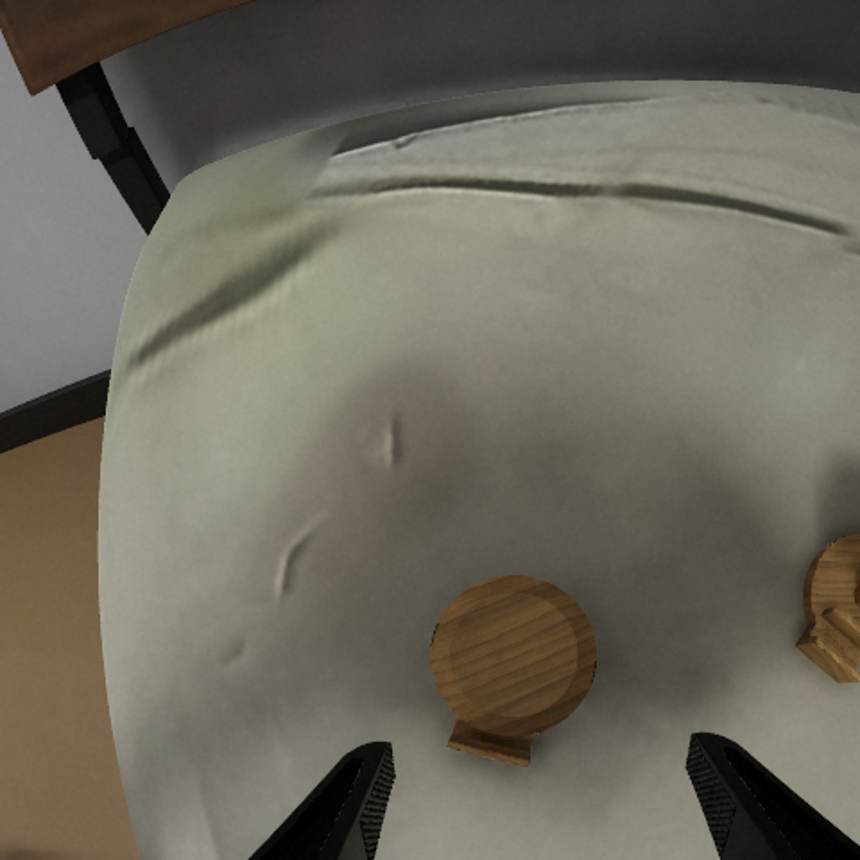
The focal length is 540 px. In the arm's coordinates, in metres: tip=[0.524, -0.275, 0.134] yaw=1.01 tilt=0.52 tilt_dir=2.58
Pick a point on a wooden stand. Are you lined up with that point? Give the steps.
Wooden stand: at (536, 679)
Spot straight below the gripper: (529, 730)
Offset right in the image: about -0.001 m
Offset up in the image: about 0.017 m
Image right, in the arm's axes = (cos(yaw), sin(yaw)) = (cos(1.01), sin(1.01)) = (0.532, 0.847)
Image up, in the arm's axes = (-sin(yaw), cos(yaw)) = (-0.847, 0.532)
Move = offset right * image right + offset up * image up = -0.001 * (0.532, 0.847) + 0.017 * (-0.847, 0.532) = (-0.015, 0.008) m
New position = tip + move = (0.524, -0.275) + (-0.015, 0.008) = (0.509, -0.267) m
Length of the move = sqrt((-0.015)^2 + 0.008^2) = 0.017 m
Lined up (within 0.02 m)? 0.017 < 0.02, so yes
